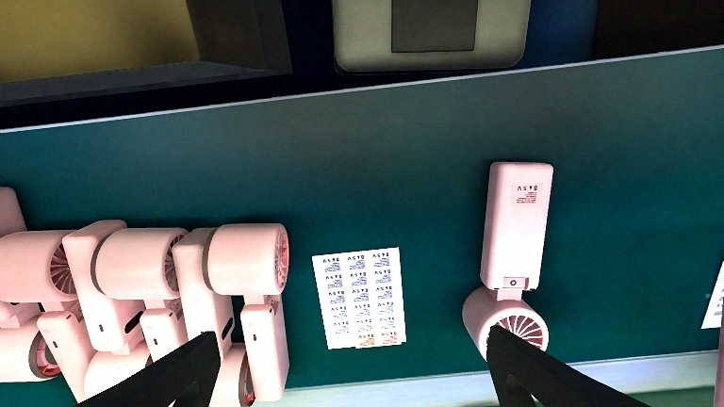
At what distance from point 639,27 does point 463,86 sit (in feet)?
2.858

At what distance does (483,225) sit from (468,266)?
0.044m

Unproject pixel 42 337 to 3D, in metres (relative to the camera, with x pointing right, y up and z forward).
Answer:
(-0.288, -0.121, 0.298)

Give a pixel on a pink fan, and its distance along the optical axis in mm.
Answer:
(250, 267), 254 mm

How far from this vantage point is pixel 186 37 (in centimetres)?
38.6

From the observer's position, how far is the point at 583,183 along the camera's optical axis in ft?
0.975

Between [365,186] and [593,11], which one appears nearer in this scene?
[365,186]

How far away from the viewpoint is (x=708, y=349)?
1.185 feet

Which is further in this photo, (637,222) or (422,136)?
(637,222)

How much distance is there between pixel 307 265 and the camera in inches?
12.67

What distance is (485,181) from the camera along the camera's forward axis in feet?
0.969

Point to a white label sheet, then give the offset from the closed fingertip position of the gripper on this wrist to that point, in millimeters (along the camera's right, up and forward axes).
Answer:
[351,302], offset (-8, -54, 225)

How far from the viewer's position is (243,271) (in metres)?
0.255

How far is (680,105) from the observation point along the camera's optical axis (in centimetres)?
27.5

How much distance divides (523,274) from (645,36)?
0.880 metres

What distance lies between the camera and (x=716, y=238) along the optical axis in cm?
31.8

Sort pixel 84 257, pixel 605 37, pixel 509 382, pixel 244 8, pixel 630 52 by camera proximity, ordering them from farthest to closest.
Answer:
pixel 605 37 > pixel 630 52 > pixel 244 8 > pixel 84 257 > pixel 509 382

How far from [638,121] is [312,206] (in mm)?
289

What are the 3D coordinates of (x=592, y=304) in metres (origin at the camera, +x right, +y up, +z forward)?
(0.239, -0.105, 0.342)
